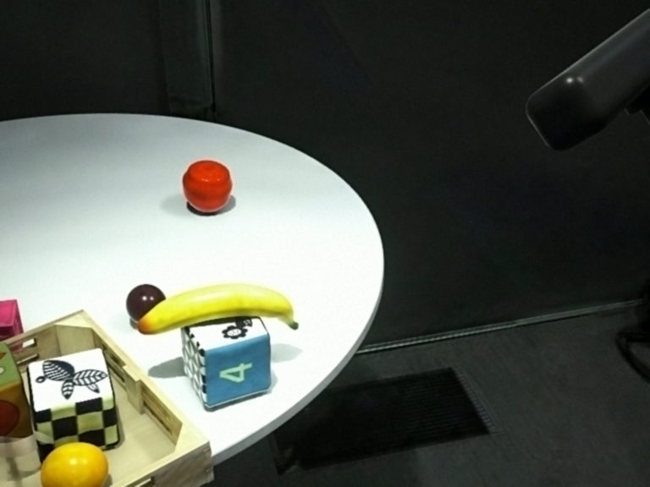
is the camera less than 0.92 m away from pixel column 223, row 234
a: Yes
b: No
b
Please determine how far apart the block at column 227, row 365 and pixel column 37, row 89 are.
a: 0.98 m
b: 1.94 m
a
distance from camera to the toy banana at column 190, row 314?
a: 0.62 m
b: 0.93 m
b
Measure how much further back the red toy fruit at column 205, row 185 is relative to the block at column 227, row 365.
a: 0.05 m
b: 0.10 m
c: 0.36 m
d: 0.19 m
c
